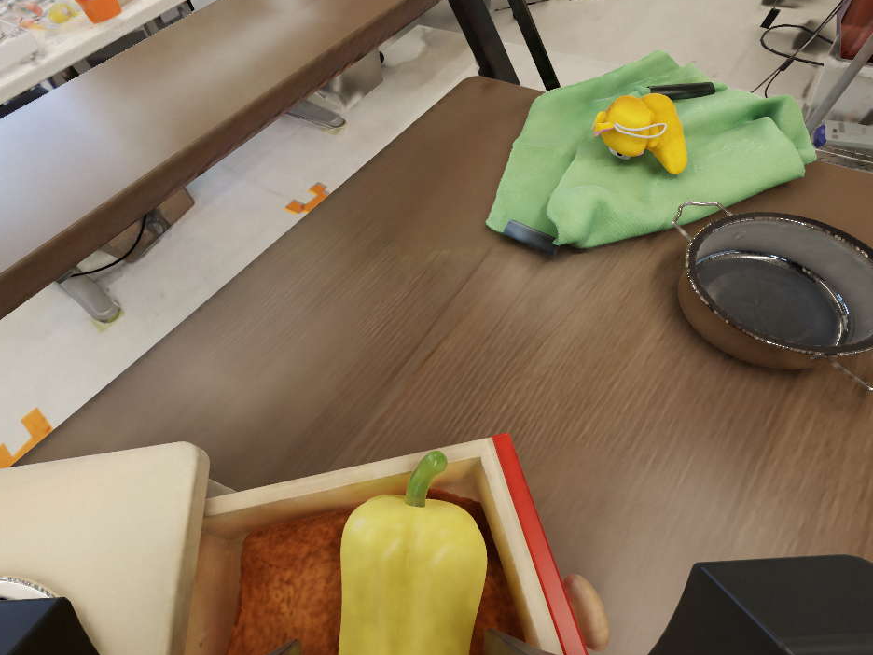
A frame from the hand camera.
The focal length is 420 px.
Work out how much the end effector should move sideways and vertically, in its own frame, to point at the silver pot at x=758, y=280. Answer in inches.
Shift 9.3 in right and 3.7 in up.
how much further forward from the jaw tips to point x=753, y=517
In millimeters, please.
About 61 mm along the axis.
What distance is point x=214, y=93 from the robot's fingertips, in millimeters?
It's 269 mm.
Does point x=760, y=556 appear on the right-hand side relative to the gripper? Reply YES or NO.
YES
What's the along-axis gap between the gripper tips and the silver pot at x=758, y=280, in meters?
0.150 m ahead.
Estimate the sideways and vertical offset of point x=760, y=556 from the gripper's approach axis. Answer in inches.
Move 6.6 in right and 0.7 in down.
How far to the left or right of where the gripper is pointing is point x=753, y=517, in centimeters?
17.2 cm right or so.
